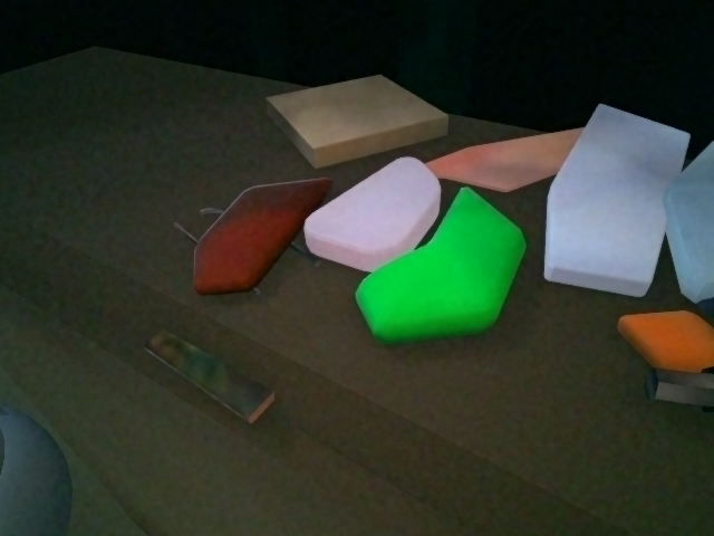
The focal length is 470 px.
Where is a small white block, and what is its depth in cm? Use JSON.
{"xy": [380, 236], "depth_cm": 17.2}
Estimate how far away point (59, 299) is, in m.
0.218
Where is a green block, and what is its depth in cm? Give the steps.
Location: (446, 284)
Endpoints: (416, 249), (488, 327)
Span in pixels = sqrt((488 - 416)^2 + (327 - 249)^2) = 106 px
Physical span: about 3.3 cm
Distance from the camera = focal length * physical span / span in pixels = 470 * 3.3 / 106 = 14.6 cm
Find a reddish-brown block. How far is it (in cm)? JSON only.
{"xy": [242, 243], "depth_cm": 17.3}
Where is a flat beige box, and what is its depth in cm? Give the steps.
Location: (411, 120)
Endpoints: (285, 134), (431, 105)
Span in pixels = sqrt((431 - 285)^2 + (134 - 105)^2) = 149 px
Physical span: about 8.4 cm
Distance from the camera = focal length * physical span / span in pixels = 470 * 8.4 / 149 = 26.5 cm
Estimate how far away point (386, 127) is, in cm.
24.4
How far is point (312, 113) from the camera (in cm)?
26.2
